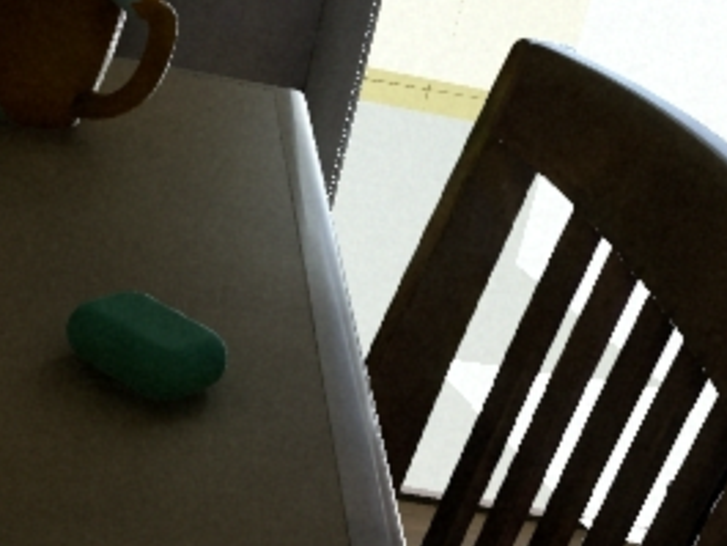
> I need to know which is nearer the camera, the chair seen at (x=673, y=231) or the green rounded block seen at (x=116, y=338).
The green rounded block.
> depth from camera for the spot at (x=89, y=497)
559 millimeters.
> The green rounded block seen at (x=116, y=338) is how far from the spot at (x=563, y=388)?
247 millimeters.
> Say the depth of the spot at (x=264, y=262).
784 millimeters.
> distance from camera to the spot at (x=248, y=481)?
594 millimeters.
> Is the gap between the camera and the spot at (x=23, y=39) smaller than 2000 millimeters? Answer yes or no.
Yes.
